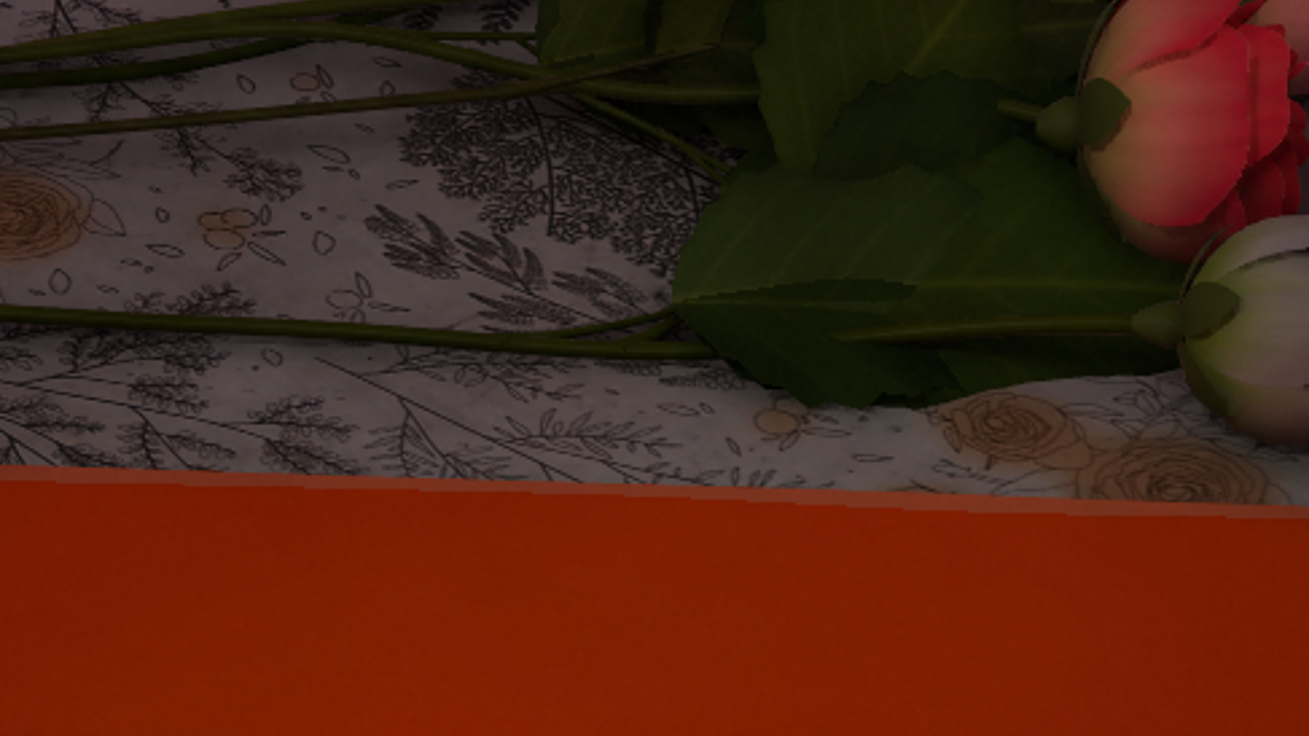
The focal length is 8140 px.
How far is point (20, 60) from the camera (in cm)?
190.9
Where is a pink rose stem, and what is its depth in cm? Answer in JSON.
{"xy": [1218, 122], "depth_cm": 183.6}
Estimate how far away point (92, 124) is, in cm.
188.5
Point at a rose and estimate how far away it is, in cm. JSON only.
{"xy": [856, 218], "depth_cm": 185.0}
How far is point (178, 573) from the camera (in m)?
1.752
